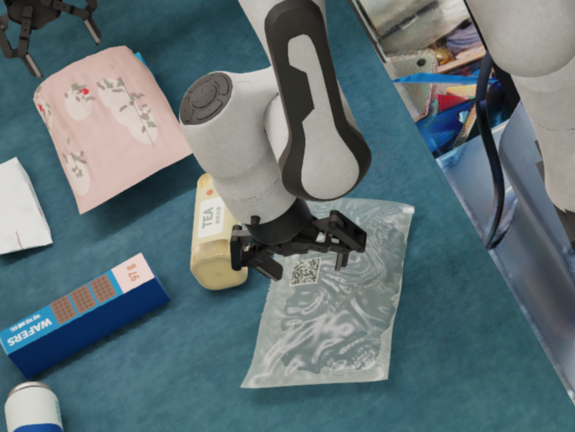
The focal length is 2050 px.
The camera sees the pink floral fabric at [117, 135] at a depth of 9 feet.
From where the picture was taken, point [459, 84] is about 11 feet away.
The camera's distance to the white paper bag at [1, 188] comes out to 9 feet.
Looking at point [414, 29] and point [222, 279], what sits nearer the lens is point [222, 279].
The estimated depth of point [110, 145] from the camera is 9 feet.
